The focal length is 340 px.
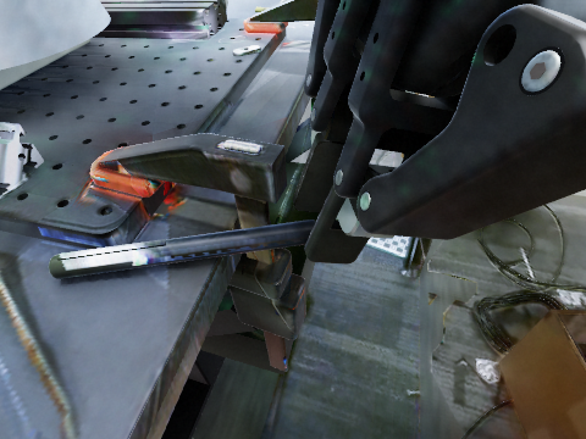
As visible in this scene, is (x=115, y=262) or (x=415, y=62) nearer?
(x=415, y=62)

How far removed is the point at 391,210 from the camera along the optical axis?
0.08m

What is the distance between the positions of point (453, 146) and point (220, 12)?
348mm

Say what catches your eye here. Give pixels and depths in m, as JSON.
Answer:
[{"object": "pen", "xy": [248, 237], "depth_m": 0.145}]

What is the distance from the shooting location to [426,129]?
9.6 centimetres

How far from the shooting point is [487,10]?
0.06 meters

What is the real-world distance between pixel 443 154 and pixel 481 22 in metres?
0.03

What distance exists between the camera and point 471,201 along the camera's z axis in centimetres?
7.0

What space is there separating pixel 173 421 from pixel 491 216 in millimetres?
754

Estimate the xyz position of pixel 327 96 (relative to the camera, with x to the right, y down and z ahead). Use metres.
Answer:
(0.012, -0.044, 0.124)

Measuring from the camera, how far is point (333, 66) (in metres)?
0.11

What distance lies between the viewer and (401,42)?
81 millimetres

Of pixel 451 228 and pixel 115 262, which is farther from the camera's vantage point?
pixel 115 262

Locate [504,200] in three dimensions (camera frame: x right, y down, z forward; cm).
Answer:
(4.2, -0.4, 7.0)

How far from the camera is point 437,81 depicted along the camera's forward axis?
0.276 ft

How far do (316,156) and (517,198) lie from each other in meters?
0.08

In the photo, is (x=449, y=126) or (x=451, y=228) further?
(x=451, y=228)

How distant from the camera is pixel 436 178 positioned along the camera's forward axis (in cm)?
6.6
